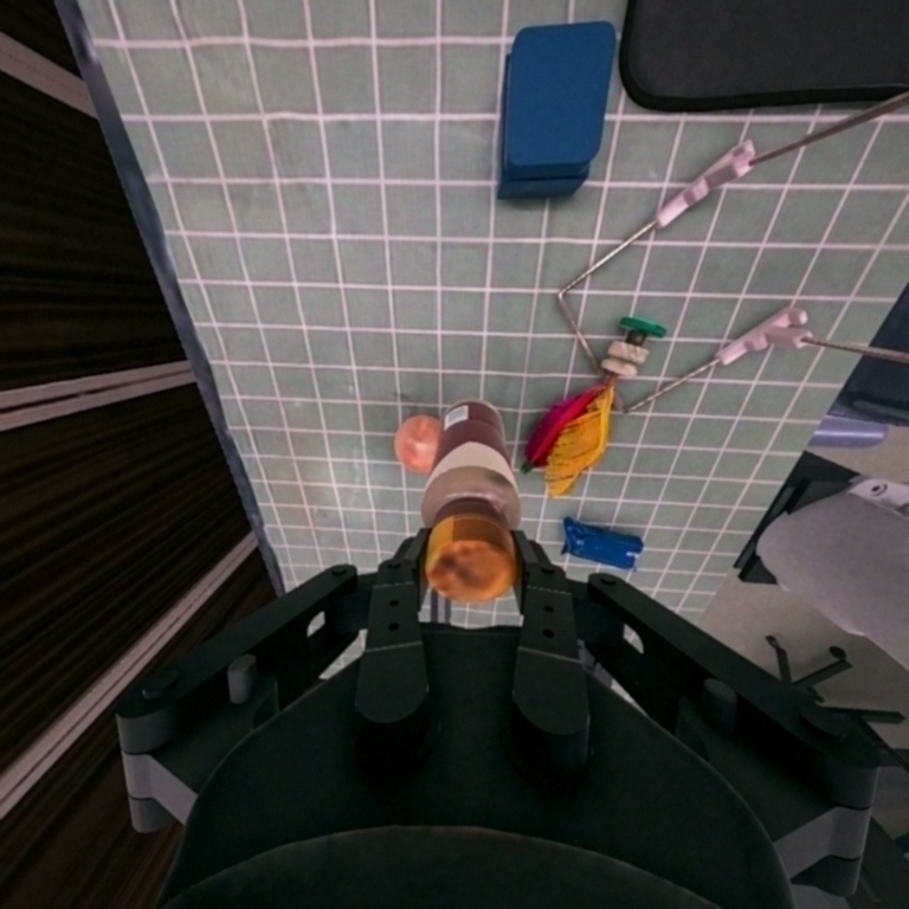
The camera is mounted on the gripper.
Question: The blue block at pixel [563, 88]: still ahead of the fingertips after they advance 0.04 m in the direction they face?
Answer: Yes

Question: How much up or down, in end-effector terms, separates the jaws' aim from the blue snack packet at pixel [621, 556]?
Answer: Down 0.110 m

Question: How far does the TCP still need to travel forward to reach the level of the blue snack packet?
Answer: 0.232 m

Question: which way in the cam pic up or down so the jaws face the wire stand at pixel [723, 174]
Answer: Up

Question: How far forward is the wire stand at pixel [723, 174], measured from the fingertips along where the gripper points?
Answer: 0.098 m

Question: What lateral offset separates the blue snack packet from the gripper's fingertips?
Answer: Right 0.196 m

Question: Which way, and how far, should the hand shift sideways to be centered on the wire stand at pixel [723, 174]?
Answer: Right 0.176 m

Question: how much do we translate the arm in the plane perpendicular to the gripper's axis to target the blue block
Answer: Right 0.055 m; up 0.266 m

